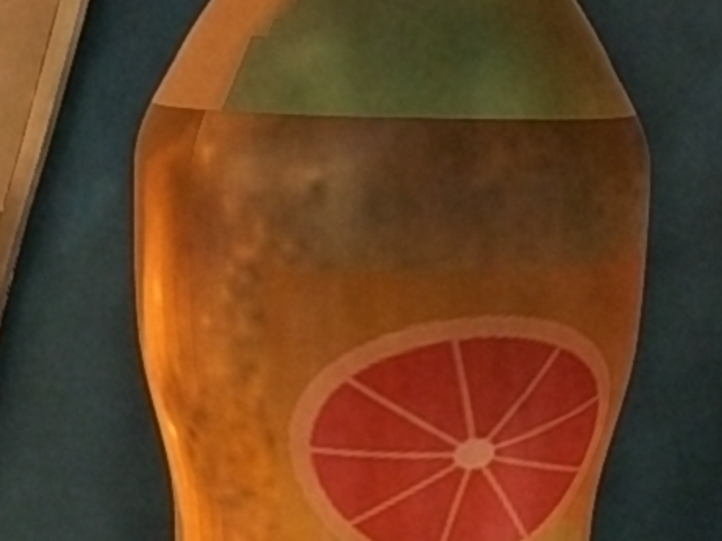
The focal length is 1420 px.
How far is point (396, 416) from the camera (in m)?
0.16
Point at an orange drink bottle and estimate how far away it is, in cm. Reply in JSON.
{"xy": [321, 391], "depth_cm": 16.5}
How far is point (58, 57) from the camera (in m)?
0.21
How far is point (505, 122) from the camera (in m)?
0.16
